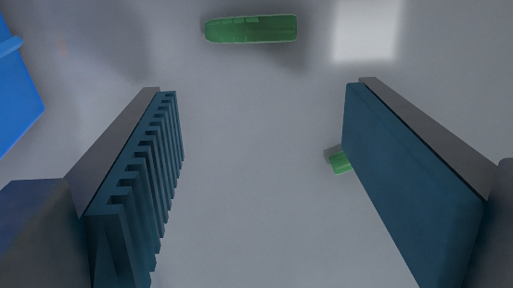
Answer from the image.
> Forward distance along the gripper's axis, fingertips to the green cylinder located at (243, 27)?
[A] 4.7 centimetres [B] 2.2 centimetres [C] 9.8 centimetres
[B]
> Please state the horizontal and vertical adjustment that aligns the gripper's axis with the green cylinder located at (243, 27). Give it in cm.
left: 0.3 centimetres and up: 1.7 centimetres
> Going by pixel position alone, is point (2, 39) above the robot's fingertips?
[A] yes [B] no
[A]
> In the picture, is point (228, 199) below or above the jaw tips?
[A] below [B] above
[A]
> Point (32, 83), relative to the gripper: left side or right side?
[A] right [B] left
[B]
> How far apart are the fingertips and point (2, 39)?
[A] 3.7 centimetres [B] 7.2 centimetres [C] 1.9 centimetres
[B]
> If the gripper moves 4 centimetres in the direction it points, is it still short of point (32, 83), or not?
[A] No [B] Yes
[A]
